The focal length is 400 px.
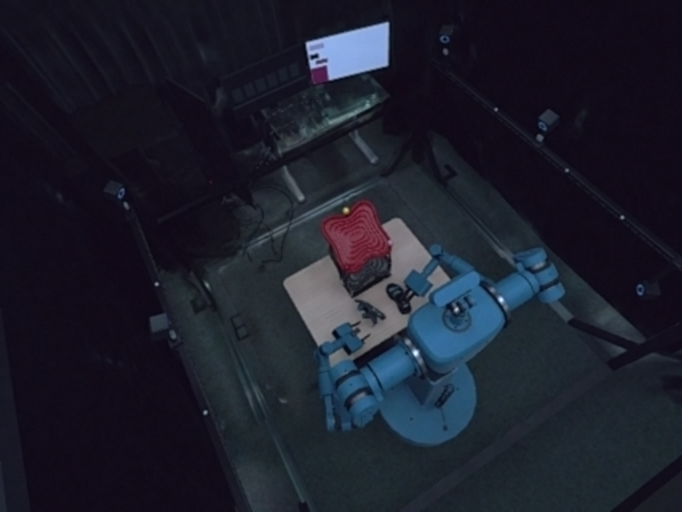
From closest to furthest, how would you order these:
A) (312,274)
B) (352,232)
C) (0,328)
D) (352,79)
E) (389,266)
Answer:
(0,328) < (352,232) < (389,266) < (312,274) < (352,79)

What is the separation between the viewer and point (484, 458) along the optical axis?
7.475 ft

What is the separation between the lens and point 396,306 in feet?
7.080

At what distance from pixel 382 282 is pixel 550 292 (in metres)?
0.975

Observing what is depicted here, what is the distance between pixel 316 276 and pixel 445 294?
4.012ft

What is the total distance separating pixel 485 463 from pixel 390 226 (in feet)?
4.758

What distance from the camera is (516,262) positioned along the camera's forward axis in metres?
1.478

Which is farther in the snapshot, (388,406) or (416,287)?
(388,406)

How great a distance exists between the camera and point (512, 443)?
7.548ft

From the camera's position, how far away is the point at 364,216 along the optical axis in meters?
1.973

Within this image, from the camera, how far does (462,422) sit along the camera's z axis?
2.148m

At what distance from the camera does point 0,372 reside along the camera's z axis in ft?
2.086

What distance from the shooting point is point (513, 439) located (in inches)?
90.93

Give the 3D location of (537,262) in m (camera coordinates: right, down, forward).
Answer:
(0.678, 0.021, 1.386)

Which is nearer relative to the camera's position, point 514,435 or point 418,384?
point 418,384

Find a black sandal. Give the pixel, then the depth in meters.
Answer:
[404,310], 2.110 meters

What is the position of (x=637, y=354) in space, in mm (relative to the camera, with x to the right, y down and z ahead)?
(1610, 532, 2182)

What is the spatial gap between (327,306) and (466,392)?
0.910m

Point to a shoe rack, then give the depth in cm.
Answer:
(361, 258), 195.3 cm
